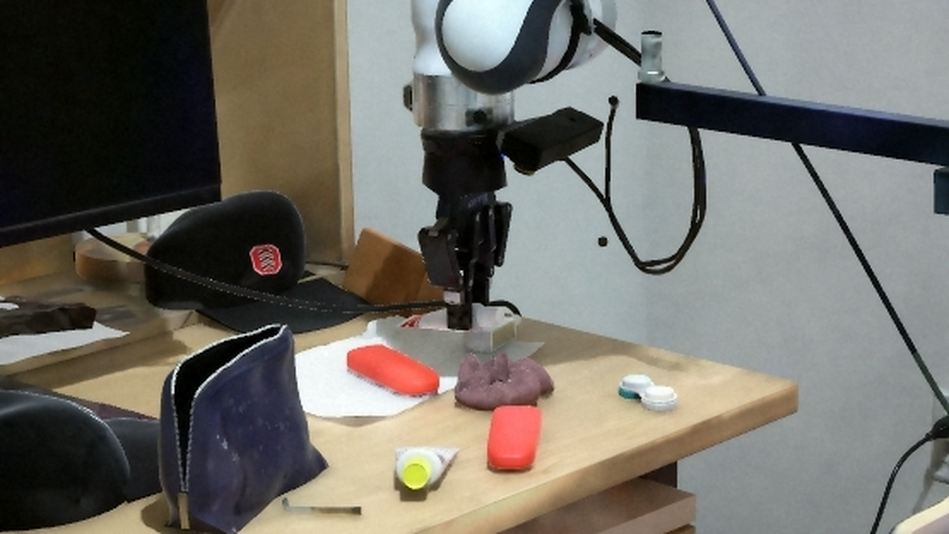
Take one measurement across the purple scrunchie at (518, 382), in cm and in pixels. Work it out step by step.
True size ≈ 8.4 cm
Edge pixels: (456, 382), (553, 382)
Size in pixels = 553 − 456 = 97 px
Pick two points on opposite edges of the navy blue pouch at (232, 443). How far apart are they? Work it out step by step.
True size ≈ 13.4 cm
Edge pixels: (205, 346), (253, 518)
Size in pixels = √((253 − 205)² + (518 − 346)²) = 179 px
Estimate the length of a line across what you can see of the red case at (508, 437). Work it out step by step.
True size ≈ 4.1 cm
Edge pixels: (489, 437), (539, 437)
Size in pixels = 539 − 489 = 50 px
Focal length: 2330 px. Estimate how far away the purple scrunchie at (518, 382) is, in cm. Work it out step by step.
Depth = focal length × true size ÷ size in pixels = 2330 × 8.4 ÷ 97 = 201.8 cm
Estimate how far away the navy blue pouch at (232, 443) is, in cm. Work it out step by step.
Depth = focal length × true size ÷ size in pixels = 2330 × 13.4 ÷ 179 = 174.4 cm
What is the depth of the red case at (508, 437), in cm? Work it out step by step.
Depth = focal length × true size ÷ size in pixels = 2330 × 4.1 ÷ 50 = 191.1 cm
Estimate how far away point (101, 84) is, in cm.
193.4
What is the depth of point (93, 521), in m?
1.748
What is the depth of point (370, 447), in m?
1.903
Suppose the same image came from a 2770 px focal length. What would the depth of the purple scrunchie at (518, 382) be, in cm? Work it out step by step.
Depth = focal length × true size ÷ size in pixels = 2770 × 8.4 ÷ 97 = 239.9 cm
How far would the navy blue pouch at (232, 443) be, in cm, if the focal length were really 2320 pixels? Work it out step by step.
Depth = focal length × true size ÷ size in pixels = 2320 × 13.4 ÷ 179 = 173.7 cm
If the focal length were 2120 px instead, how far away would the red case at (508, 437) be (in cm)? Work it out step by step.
Depth = focal length × true size ÷ size in pixels = 2120 × 4.1 ÷ 50 = 173.8 cm
